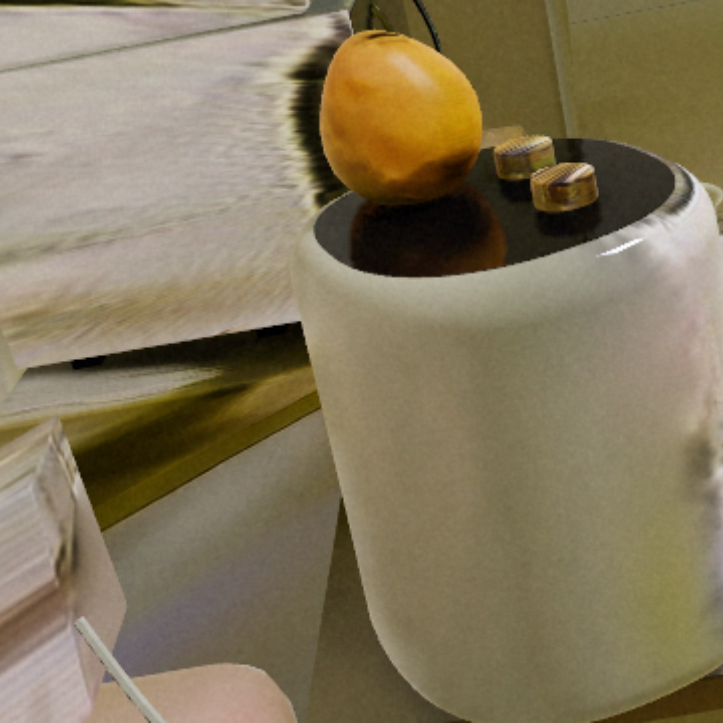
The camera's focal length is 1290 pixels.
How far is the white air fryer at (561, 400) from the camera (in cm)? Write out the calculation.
Physical size ≈ 31.9 cm
Opposite edges: (501, 142), (633, 708)
Apparent size = √((633 − 501)² + (708 − 142)²) = 581 px
Depth = focal length × physical size ÷ apparent size = 1290 × 31.9 ÷ 581 = 70.8 cm
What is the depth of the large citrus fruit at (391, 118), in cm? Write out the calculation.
Physical size ≈ 9.2 cm
Opposite edges: (329, 70), (466, 176)
Apparent size = √((466 − 329)² + (176 − 70)²) = 173 px
Depth = focal length × physical size ÷ apparent size = 1290 × 9.2 ÷ 173 = 68.6 cm
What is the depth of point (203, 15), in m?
0.937
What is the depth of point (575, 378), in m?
0.618
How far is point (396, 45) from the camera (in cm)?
68.1
